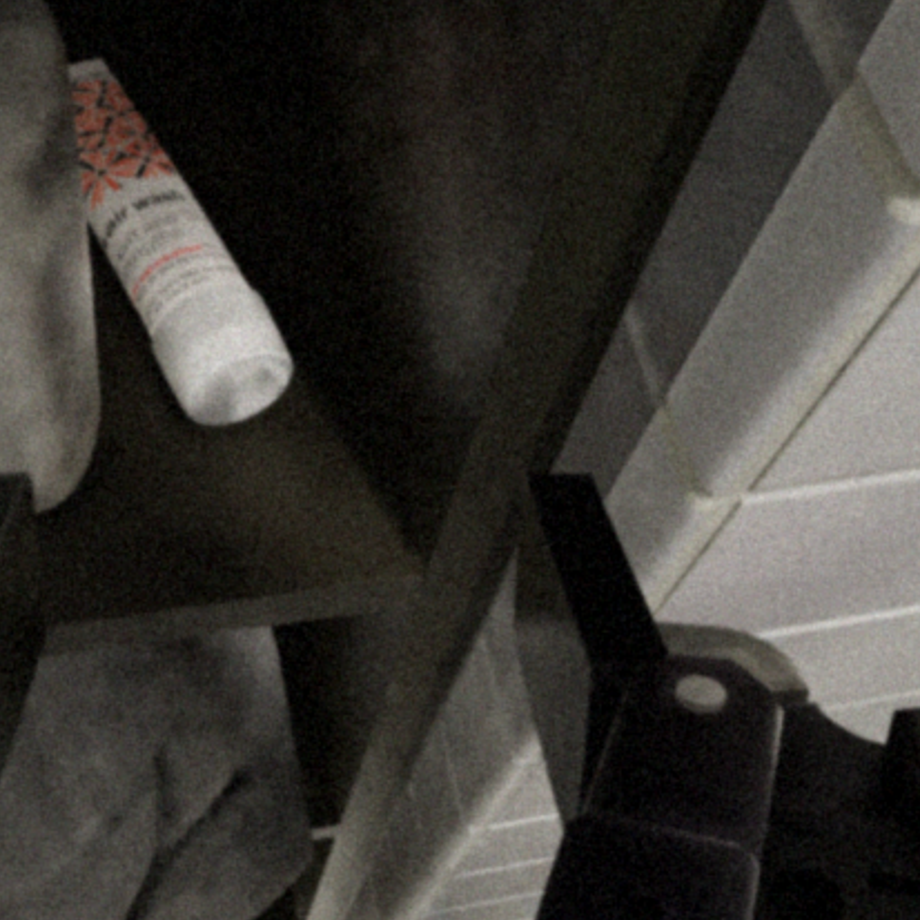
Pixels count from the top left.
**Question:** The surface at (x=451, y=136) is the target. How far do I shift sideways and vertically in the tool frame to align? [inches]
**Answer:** Move the gripper 1.1 in to the right and 0.8 in up.

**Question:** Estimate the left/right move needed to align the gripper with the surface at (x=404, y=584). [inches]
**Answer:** About 1.0 in to the right, I think.

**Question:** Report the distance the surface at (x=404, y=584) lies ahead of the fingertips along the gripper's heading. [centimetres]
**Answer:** 13.2 cm more.

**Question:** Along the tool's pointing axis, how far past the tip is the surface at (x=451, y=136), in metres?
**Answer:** Roughly 0.105 m ahead of the tips.

